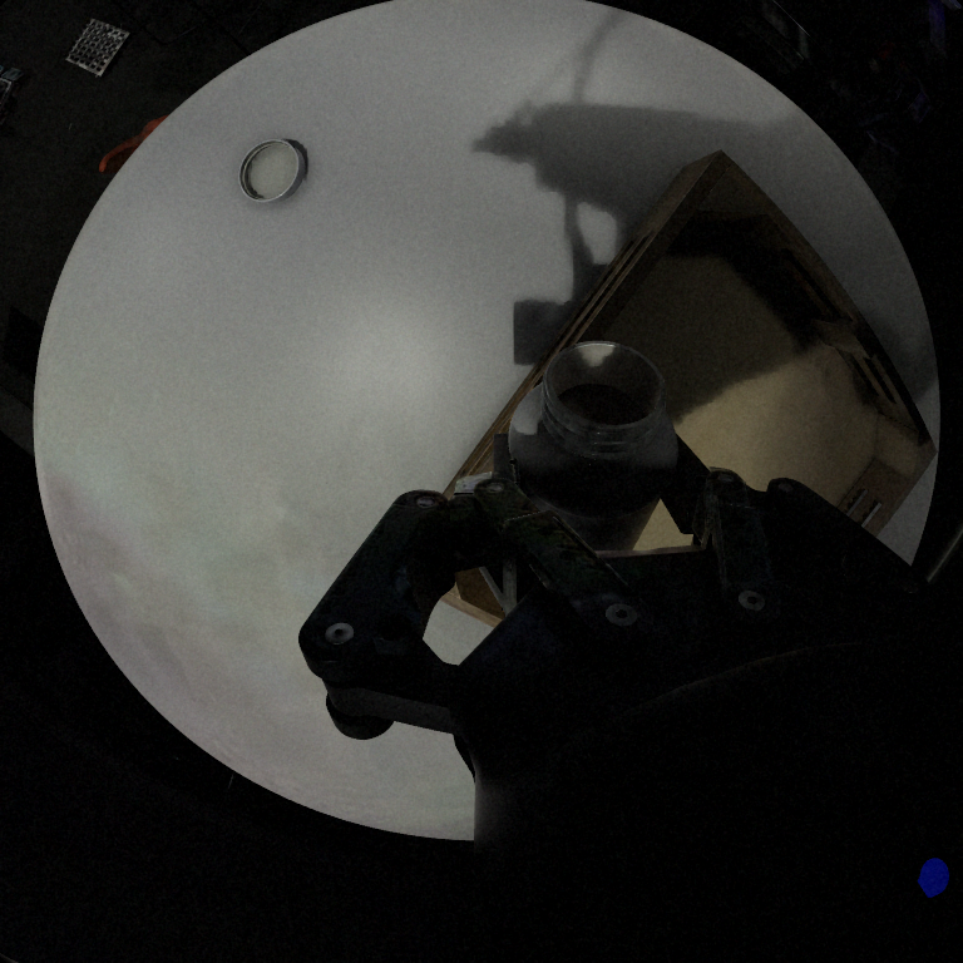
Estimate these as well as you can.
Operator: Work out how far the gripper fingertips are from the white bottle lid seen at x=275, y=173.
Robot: It's 239 mm.
